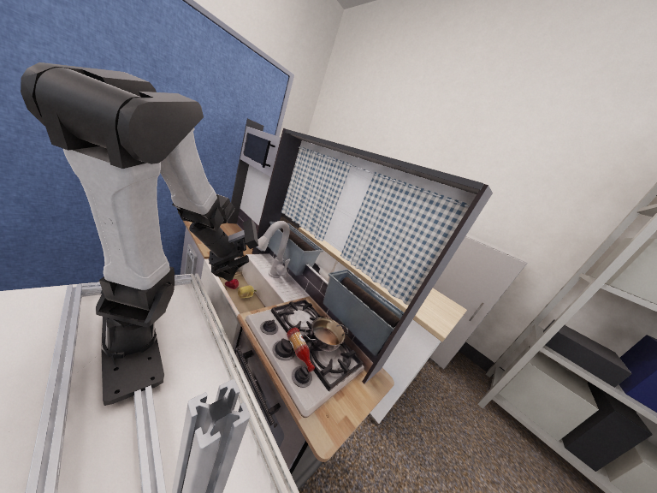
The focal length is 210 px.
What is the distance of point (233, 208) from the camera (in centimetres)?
56.6

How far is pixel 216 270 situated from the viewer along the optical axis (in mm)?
558

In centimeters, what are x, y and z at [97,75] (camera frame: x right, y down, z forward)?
(-23.8, -17.6, 21.2)

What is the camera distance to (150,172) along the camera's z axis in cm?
25.1

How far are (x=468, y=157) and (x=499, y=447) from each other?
190.4 cm

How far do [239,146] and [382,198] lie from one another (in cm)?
87.0

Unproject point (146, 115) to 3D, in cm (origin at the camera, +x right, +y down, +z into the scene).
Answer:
(-18.3, -13.2, 20.7)

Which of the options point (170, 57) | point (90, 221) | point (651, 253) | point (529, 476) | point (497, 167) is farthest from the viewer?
point (497, 167)

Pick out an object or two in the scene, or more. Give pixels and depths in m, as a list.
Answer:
- faucet (284,224): 0.719 m
- trough (296,264): 0.781 m
- red bottle (300,352): 0.492 m
- microwave door (263,142): 0.863 m
- metal pot (328,340): 0.574 m

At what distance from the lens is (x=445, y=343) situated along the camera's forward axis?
1398 millimetres

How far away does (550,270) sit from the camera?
138.5 centimetres

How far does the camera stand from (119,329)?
32.7cm

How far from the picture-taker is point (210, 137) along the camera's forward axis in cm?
95.9

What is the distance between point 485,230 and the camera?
1.619 metres

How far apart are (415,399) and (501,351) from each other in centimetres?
91.4

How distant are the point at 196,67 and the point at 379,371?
1280 mm

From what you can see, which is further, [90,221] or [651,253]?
[651,253]

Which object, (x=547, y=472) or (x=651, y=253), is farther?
(x=547, y=472)
